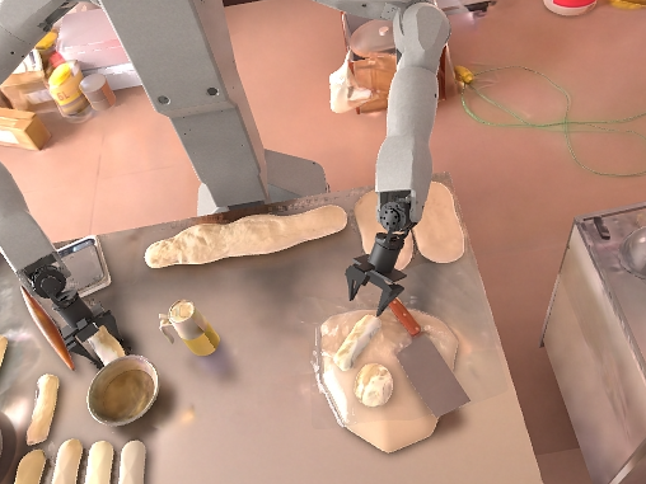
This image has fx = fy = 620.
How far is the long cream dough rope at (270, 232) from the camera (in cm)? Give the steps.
True size: about 52.2 cm
Edges: (146, 252), (347, 220)
Size in pixels = sqrt((347 - 146)^2 + (252 - 220)^2) = 204 px
Depth = focal length * true size / size in pixels = 620 * 52.2 / 204 = 158.6 cm
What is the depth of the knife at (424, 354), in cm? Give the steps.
True size: about 8.6 cm
Edges: (403, 369), (436, 347)
Size in pixels = sqrt((436 - 403)^2 + (369 - 347)^2) = 40 px
Depth = focal length * true size / size in pixels = 620 * 8.6 / 40 = 133.3 cm
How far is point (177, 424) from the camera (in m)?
1.368
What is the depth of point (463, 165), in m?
2.760
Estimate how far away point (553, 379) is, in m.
2.162
